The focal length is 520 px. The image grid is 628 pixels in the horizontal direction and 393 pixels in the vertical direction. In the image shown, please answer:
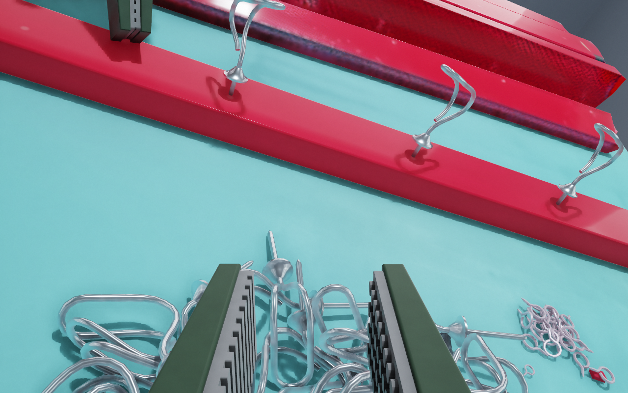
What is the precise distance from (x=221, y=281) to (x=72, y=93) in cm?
18.5

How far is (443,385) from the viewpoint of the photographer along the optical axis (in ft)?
0.25

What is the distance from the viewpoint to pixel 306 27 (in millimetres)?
365

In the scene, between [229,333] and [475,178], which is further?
[475,178]

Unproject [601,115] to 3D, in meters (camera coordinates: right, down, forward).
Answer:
(0.250, -0.071, 0.453)

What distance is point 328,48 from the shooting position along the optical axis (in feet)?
1.21

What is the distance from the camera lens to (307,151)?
0.889 feet

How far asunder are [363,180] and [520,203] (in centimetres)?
9.5

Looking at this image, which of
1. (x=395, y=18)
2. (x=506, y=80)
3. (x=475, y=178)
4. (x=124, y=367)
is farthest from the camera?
(x=506, y=80)

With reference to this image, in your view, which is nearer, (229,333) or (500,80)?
(229,333)

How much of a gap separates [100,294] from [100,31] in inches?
6.14

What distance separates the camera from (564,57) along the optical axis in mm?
433

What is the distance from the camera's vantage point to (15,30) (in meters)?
0.24

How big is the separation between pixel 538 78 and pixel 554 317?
0.25m

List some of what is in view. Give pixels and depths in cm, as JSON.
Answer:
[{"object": "red strip", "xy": [46, 42], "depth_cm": 24.2}]

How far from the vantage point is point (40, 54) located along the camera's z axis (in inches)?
9.29

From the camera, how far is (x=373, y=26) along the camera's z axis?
399mm

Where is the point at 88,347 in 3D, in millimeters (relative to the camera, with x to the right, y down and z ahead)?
(-65, 43, 151)
